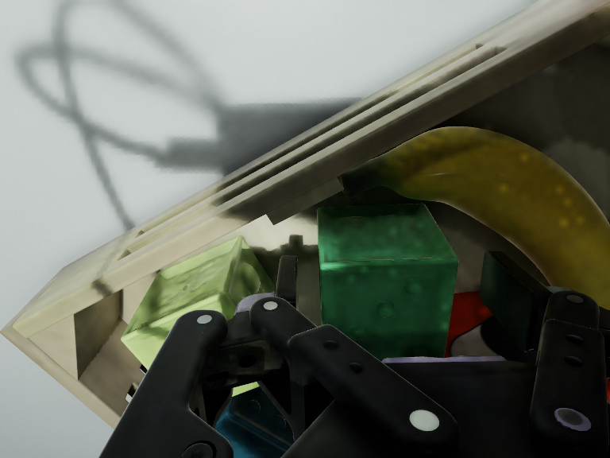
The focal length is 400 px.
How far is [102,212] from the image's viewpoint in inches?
8.33

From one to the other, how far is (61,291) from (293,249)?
4.31 inches

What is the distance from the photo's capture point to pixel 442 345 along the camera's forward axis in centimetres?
17.6

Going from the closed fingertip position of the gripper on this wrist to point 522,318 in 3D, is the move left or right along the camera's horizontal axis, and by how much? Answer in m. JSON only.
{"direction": "right", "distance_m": 0.037}

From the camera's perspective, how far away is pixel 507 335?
19.5 cm

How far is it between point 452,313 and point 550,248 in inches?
2.41

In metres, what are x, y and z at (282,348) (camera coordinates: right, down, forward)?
(-0.006, 0.030, 0.102)

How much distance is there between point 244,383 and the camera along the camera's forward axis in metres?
0.117

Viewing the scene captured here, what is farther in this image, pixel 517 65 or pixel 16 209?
pixel 16 209

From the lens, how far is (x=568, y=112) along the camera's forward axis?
0.183 m

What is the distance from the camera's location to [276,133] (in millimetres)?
193

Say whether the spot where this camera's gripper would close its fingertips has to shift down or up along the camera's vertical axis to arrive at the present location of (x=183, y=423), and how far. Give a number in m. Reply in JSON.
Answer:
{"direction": "down", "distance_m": 0.021}

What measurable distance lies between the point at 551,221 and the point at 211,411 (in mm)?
149

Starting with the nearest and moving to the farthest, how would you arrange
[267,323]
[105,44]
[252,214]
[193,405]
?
[193,405] → [267,323] → [252,214] → [105,44]

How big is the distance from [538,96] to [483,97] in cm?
6.7

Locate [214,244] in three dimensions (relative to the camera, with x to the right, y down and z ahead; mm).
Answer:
(-48, 8, 214)

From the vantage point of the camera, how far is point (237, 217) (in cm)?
15.3

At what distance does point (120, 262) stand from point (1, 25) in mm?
112

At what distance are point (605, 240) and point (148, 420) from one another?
0.191 m

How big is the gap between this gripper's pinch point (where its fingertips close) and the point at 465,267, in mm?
72

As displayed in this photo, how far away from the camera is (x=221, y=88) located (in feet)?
0.600

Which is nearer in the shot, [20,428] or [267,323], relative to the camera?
[267,323]

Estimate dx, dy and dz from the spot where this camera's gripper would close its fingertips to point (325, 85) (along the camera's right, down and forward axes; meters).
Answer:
(-0.025, -0.081, 0.010)

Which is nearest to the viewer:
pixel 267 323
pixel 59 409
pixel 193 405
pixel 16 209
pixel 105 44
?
pixel 193 405

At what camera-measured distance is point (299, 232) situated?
0.691ft

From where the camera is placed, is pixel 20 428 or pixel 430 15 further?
pixel 20 428

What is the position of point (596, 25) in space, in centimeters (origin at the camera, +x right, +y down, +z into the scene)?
(8.9, -6.2, 12.3)
